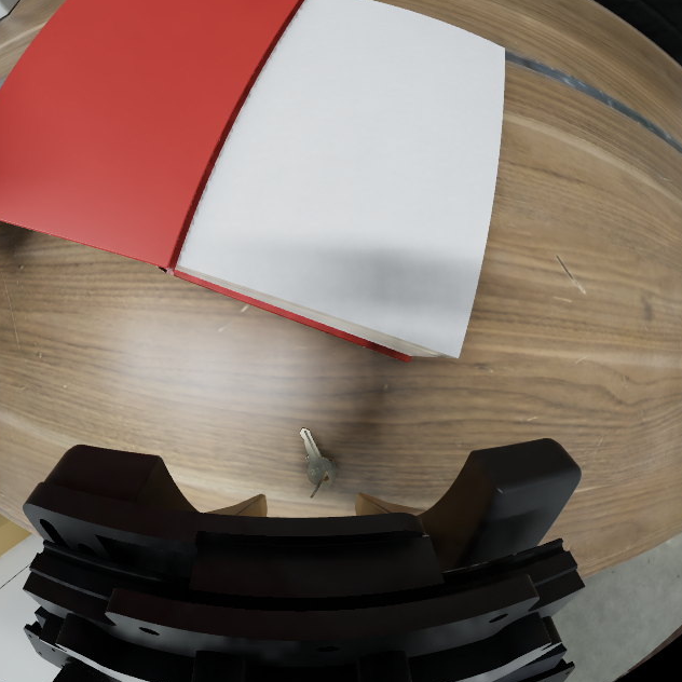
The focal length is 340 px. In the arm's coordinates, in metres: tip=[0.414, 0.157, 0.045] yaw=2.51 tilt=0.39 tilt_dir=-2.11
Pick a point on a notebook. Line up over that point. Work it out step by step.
Notebook: at (340, 169)
Where the gripper would land: (312, 467)
Gap right in the image ≈ 0.014 m
Gap up in the image ≈ 0.162 m
Image right, in the arm's axes = (cos(yaw), sin(yaw)) = (cos(2.51), sin(2.51)) = (-0.807, 0.590)
Image up, in the arm's axes = (-sin(yaw), cos(yaw)) = (-0.590, -0.807)
Move = gap right * image right + gap up * image up = 0.014 * (-0.807, 0.590) + 0.162 * (-0.590, -0.807) = (-0.107, -0.122) m
Target = tip + move = (0.414, 0.157) + (-0.107, -0.122) = (0.307, 0.035) m
Distance to move = sqrt((-0.107)^2 + (-0.122)^2) = 0.162 m
Already lined up (within 0.02 m)? 0.162 >= 0.02, so no
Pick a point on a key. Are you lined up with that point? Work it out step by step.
Key: at (328, 467)
Where the gripper would land: (312, 467)
Gap right in the image ≈ 0.009 m
Gap up in the image ≈ -0.001 m
Image right, in the arm's axes = (cos(yaw), sin(yaw)) = (cos(2.51), sin(2.51)) = (-0.807, 0.590)
Image up, in the arm's axes = (-sin(yaw), cos(yaw)) = (-0.590, -0.807)
Move = gap right * image right + gap up * image up = 0.009 * (-0.807, 0.590) + (-0.001) * (-0.590, -0.807) = (-0.007, 0.006) m
Target = tip + move = (0.414, 0.157) + (-0.007, 0.006) = (0.407, 0.163) m
Distance to move = sqrt((-0.007)^2 + 0.006^2) = 0.009 m
Lined up (within 0.02 m)? 0.009 < 0.02, so yes
